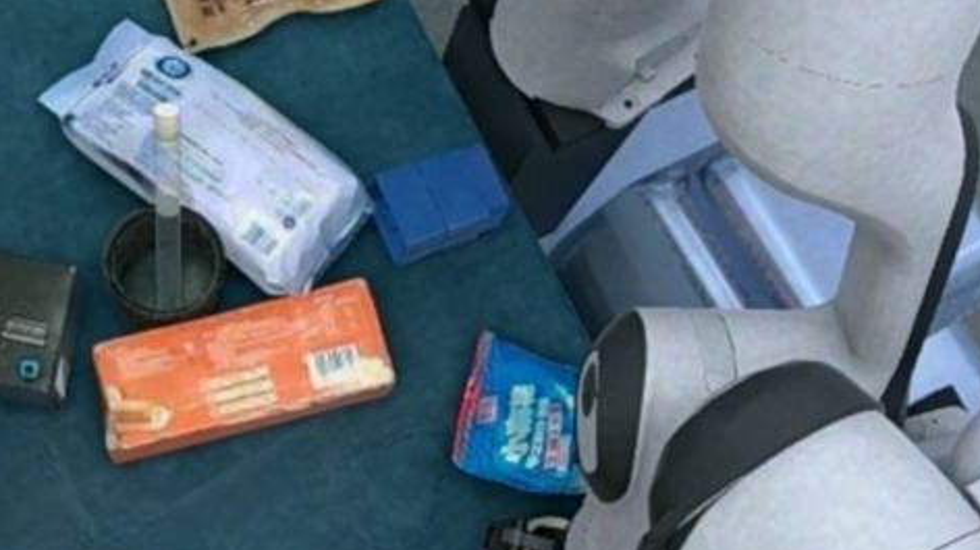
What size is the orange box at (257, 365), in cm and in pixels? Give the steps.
Actual span ≈ 22.2 cm
Endpoints: (104, 404), (381, 335)
Span in the image = √((381 - 104)² + (404 - 335)²) = 285 px
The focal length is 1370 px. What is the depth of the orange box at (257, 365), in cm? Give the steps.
Distance = focal length · actual span / span in the image = 1370 · 22.2 / 285 = 106.7 cm
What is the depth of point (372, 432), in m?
1.12
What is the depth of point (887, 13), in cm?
53.1
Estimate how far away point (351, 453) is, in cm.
111.9
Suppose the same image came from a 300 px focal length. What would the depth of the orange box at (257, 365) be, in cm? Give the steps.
Distance = focal length · actual span / span in the image = 300 · 22.2 / 285 = 23.4 cm
